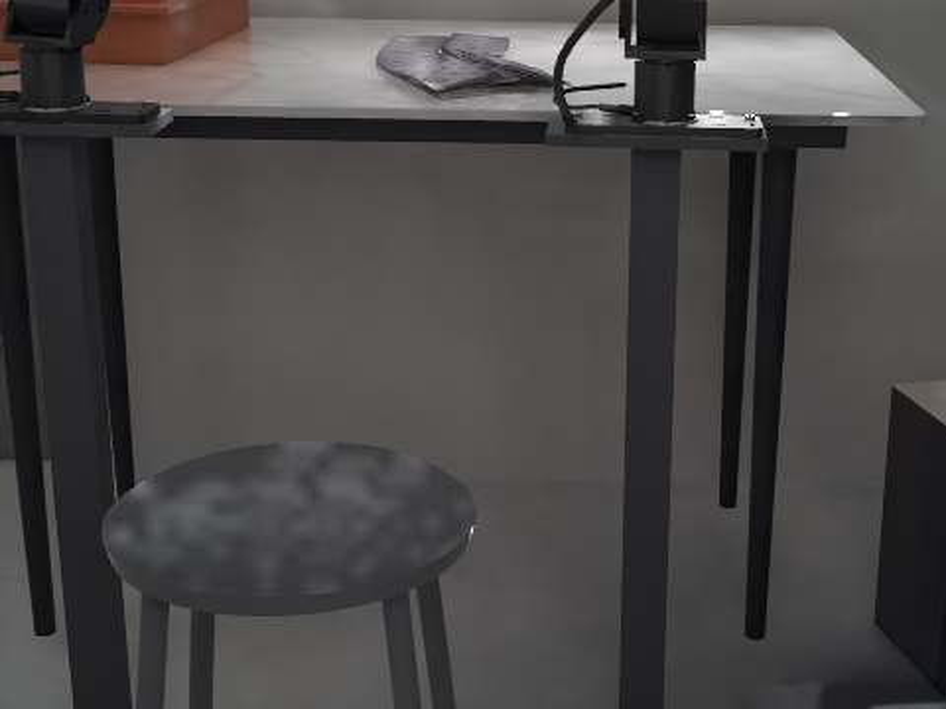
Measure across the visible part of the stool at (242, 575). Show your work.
Physical span ~ 26.4 cm
Opposite edges: (120, 575), (439, 575)
Span in the image = 439 - 120 = 319 px
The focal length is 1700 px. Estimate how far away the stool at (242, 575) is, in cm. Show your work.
Depth = focal length * physical span / span in the image = 1700 * 26.4 / 319 = 140.7 cm
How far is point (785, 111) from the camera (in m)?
1.880
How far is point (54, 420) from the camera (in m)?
1.823
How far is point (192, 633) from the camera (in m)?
1.681
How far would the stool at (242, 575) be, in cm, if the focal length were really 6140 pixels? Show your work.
Depth = focal length * physical span / span in the image = 6140 * 26.4 / 319 = 508.1 cm
